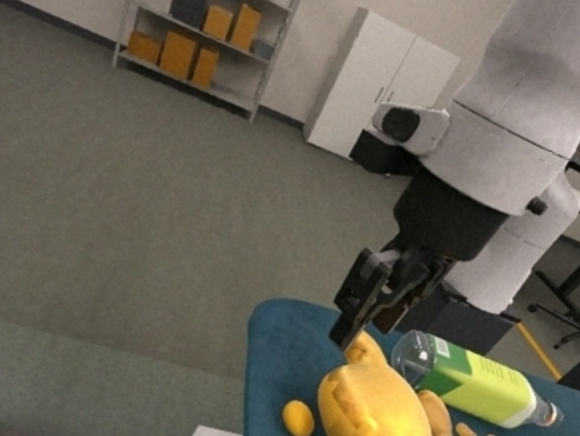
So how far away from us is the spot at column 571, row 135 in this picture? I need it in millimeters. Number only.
261
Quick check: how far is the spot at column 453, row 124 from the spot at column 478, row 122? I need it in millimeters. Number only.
17
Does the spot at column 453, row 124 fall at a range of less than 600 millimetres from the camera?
Yep
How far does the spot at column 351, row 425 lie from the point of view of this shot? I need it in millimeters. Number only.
314
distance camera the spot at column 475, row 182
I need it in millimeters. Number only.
274
